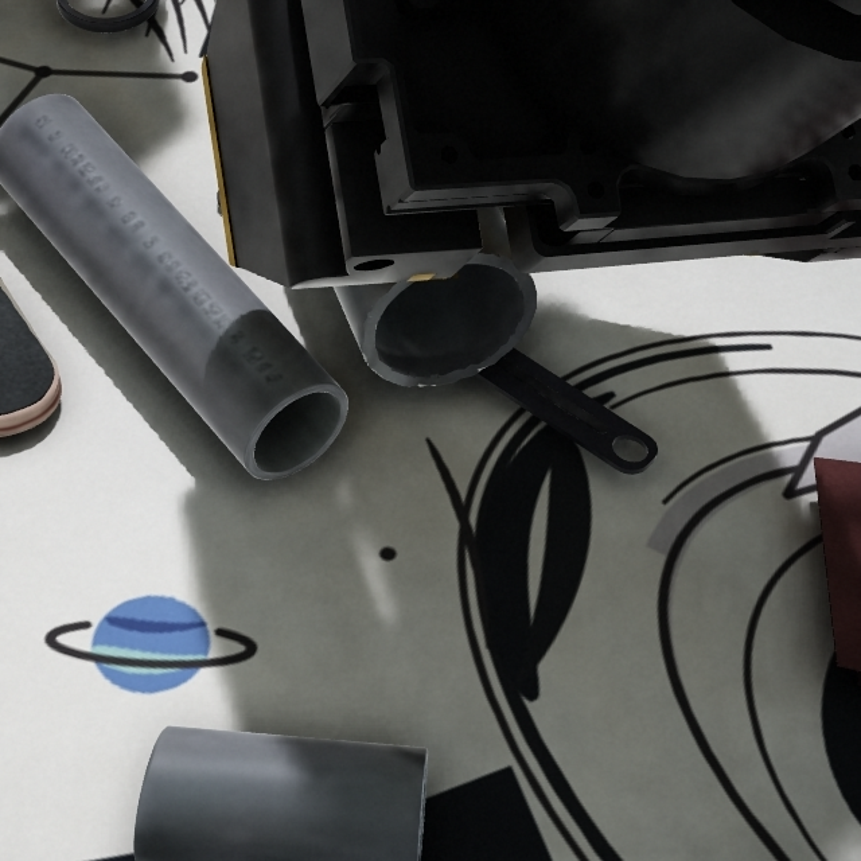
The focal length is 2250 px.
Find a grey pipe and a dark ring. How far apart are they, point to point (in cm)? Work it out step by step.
Grey pipe: at (179, 307), depth ~ 39.6 cm
Dark ring: at (116, 27), depth ~ 47.0 cm
Difference across the image ~ 6.6 cm
Depth difference = 47.0 - 39.6 = 7.4 cm
Straight-line distance = sqrt(difference across the image**2 + depth difference**2) = sqrt(6.6**2 + 7.4**2) = 9.9 cm
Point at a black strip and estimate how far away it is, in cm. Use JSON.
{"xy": [565, 415], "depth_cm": 40.8}
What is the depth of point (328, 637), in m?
0.379
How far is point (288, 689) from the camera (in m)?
0.372
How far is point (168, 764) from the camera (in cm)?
33.7
